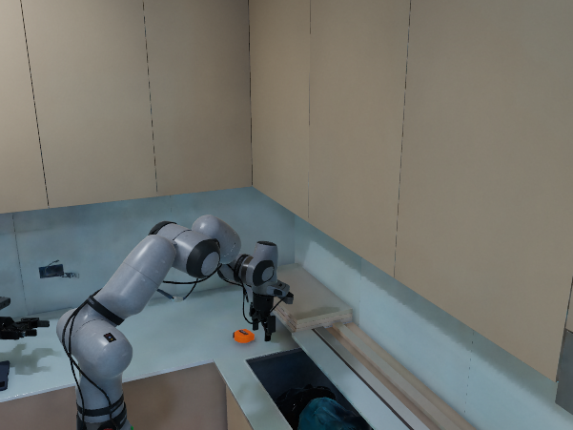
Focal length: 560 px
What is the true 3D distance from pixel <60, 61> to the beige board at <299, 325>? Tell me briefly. Just about 123 cm.
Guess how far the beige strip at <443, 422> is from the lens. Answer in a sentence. The beige strip at <443, 422> sits about 160 cm away.
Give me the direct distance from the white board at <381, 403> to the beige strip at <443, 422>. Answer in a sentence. That's roughly 18 cm.
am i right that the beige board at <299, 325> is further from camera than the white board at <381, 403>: Yes
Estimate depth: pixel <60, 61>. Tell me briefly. 176 cm from the camera.
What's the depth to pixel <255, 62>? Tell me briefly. 195 cm or so.
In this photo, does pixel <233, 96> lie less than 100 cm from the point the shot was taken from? No
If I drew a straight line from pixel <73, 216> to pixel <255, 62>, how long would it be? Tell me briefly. About 95 cm, straight-line.
